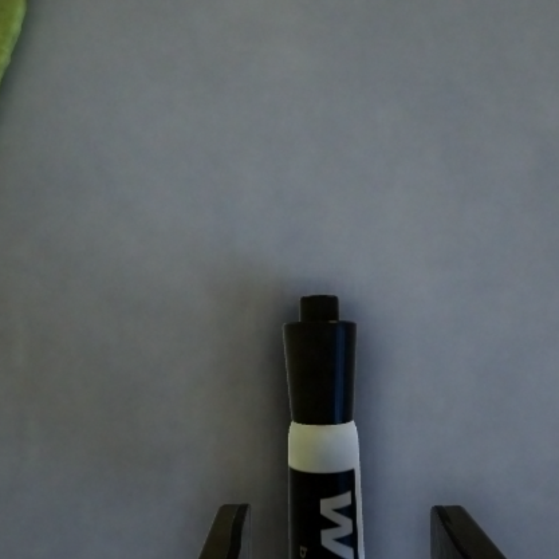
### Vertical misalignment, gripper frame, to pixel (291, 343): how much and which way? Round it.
Up by 4 centimeters.

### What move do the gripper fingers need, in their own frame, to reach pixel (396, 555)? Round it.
Right by 2 centimeters, down by 1 centimeter, forward by 2 centimeters.

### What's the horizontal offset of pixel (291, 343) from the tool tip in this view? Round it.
Left by 1 centimeter.

